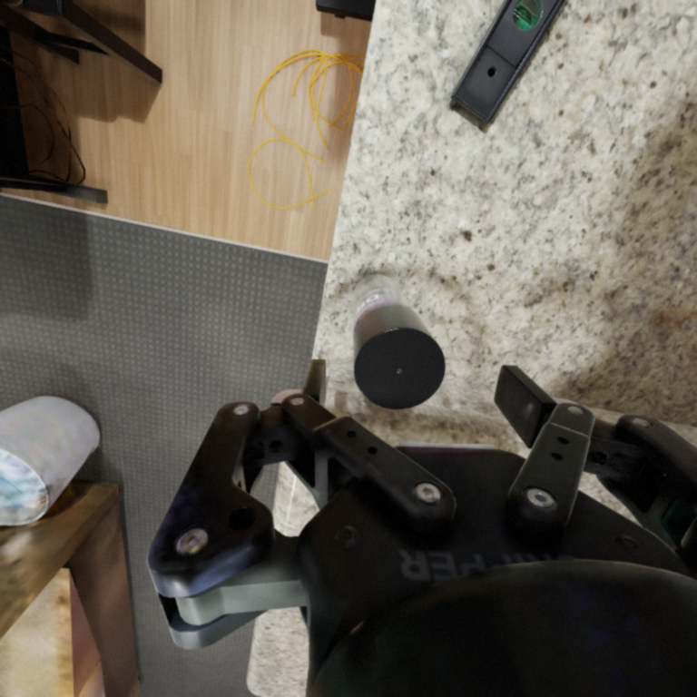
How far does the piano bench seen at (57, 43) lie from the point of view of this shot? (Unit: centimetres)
82.7
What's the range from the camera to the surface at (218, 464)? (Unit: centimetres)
8.5
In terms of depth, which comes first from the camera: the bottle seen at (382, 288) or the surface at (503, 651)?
surface at (503, 651)
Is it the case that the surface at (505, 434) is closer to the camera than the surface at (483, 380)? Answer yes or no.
yes
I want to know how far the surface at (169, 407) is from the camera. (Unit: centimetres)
139.8
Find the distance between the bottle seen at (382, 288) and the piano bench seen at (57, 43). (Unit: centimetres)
122.1
